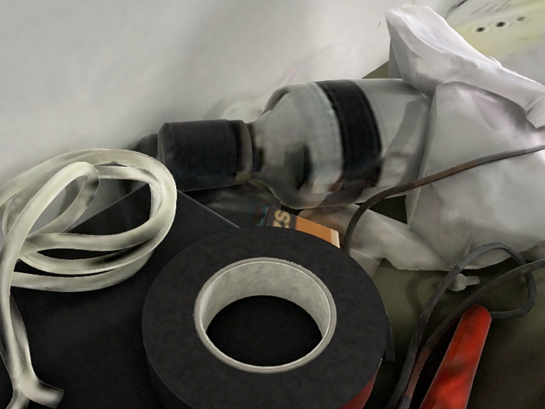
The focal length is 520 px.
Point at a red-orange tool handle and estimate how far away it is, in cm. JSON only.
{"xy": [447, 377], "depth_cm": 22.1}
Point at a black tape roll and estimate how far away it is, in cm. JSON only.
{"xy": [358, 318], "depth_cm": 17.3}
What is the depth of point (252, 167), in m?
0.277
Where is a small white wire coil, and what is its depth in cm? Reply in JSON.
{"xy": [32, 187], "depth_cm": 19.6}
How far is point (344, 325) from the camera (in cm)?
17.0
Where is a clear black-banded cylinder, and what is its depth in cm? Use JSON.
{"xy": [309, 161], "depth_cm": 26.9}
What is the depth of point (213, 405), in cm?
14.8
